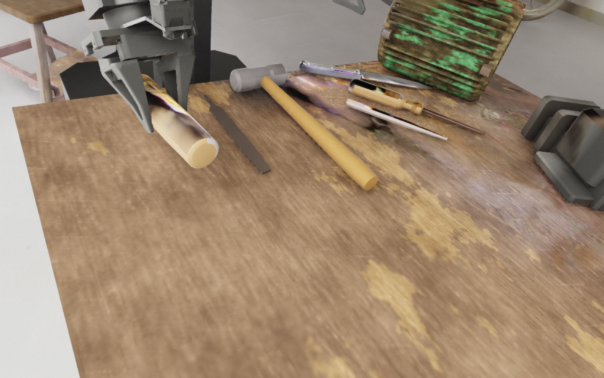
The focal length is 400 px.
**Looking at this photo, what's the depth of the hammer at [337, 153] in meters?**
0.538m

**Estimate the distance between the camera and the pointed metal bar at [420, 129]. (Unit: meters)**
0.654m

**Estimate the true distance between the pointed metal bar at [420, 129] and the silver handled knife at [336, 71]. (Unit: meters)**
0.202m

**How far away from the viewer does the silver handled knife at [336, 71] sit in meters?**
0.747m

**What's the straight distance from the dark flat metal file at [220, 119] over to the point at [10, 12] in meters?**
0.956m

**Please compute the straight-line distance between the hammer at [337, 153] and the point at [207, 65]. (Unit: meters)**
0.790m

